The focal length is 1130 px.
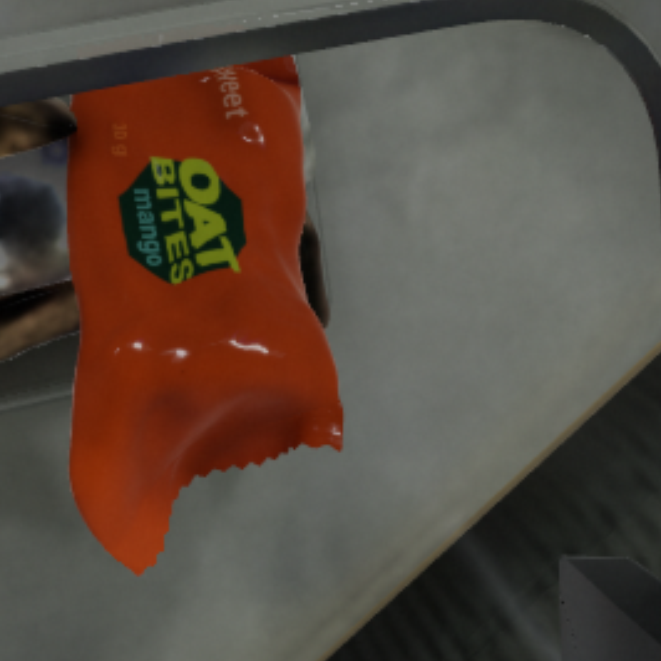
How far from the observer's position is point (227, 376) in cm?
19.7

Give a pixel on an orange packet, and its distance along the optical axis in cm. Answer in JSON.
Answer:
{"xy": [195, 279], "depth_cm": 20.6}

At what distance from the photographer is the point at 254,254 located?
0.21 metres

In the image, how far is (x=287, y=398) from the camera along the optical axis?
205mm

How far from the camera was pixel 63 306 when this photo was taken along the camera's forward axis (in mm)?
259

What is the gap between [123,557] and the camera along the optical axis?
20.2cm

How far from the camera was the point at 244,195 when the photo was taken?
0.722 feet

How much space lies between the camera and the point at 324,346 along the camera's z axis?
20.8 cm
